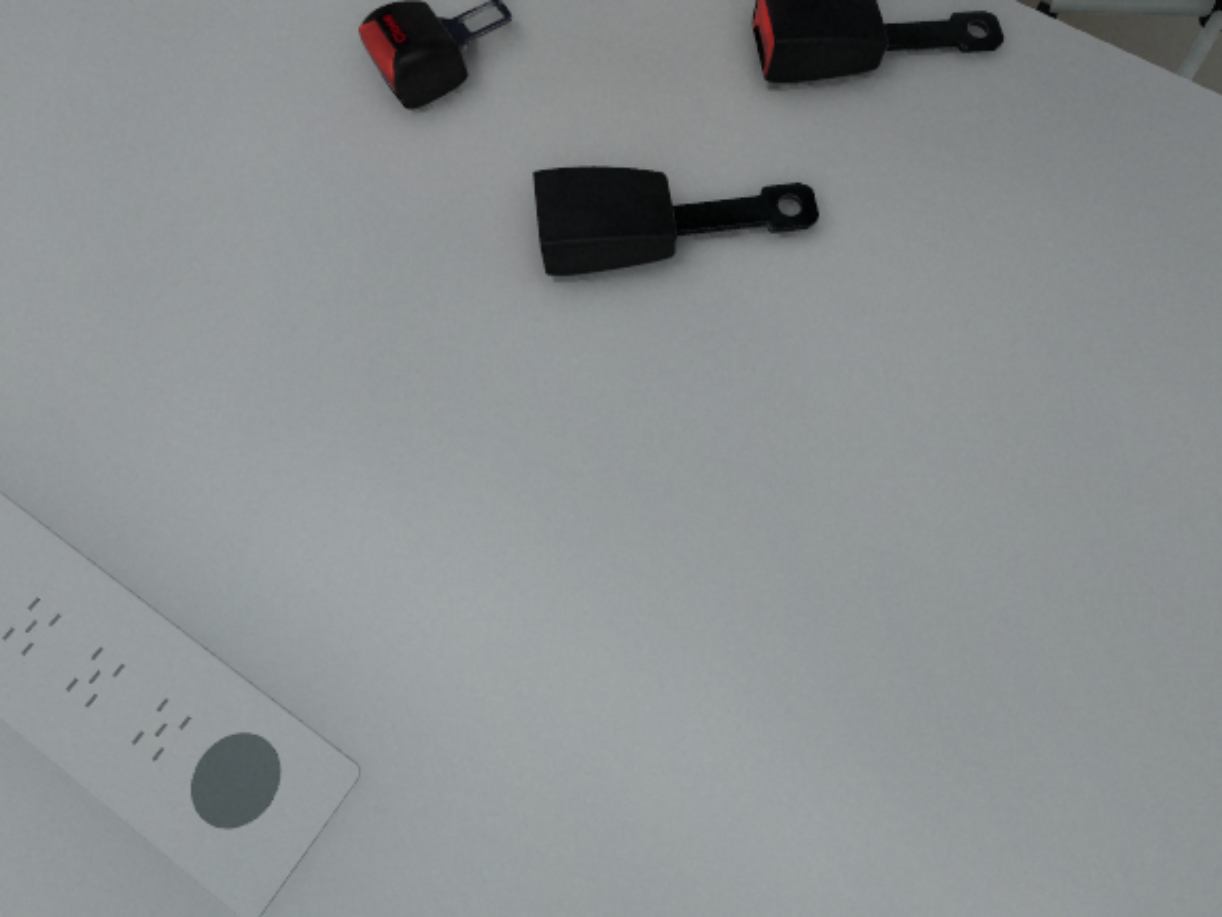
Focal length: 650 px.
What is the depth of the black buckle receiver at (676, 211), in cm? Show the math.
Real size ≈ 15.7 cm
Opposite edges: (537, 224), (814, 199)
Size in pixels = √((814 - 537)² + (224 - 199)²) = 278 px
Distance from the camera = focal length · real size / size in pixels = 650 · 15.7 / 278 = 36.7 cm
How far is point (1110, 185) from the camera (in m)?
0.382
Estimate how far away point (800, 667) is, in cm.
30.6
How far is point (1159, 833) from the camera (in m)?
0.288
